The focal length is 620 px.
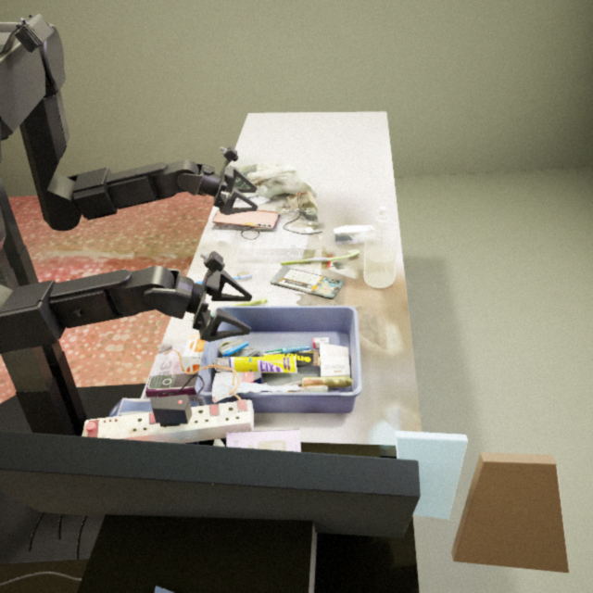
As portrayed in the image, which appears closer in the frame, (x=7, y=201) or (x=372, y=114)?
(x=7, y=201)

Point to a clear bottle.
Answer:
[381,275]

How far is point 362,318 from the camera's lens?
4.401 feet

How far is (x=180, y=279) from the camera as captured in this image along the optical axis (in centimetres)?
112.9

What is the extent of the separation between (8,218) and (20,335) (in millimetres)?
358

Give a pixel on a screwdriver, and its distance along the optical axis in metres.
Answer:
[343, 380], 1.161 metres

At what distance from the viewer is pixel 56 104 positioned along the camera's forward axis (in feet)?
4.424

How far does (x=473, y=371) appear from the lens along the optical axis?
7.728 ft

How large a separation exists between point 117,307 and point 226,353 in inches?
9.01

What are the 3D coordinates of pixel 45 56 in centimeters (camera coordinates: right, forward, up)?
(-50.2, 124.9, 48.0)

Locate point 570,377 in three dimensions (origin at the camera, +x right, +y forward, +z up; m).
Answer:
(1.014, 2.309, -0.300)

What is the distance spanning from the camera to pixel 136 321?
2.674 metres

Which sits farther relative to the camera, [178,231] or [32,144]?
[178,231]

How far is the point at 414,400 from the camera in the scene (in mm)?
1143

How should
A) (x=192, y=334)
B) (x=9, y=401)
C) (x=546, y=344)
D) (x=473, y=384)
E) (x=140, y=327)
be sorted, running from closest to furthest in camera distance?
(x=192, y=334) < (x=9, y=401) < (x=473, y=384) < (x=546, y=344) < (x=140, y=327)

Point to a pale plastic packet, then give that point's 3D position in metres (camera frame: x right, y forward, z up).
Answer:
(223, 389), at (-0.127, 1.088, -0.162)

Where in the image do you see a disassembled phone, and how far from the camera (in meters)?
(296, 279), 1.455 meters

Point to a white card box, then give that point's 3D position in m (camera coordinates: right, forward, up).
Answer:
(331, 360), at (0.068, 1.212, -0.125)

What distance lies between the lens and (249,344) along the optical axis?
1283 mm

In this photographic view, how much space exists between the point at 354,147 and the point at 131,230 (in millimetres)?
1639

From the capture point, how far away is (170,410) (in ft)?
3.258

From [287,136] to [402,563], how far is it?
151.2cm
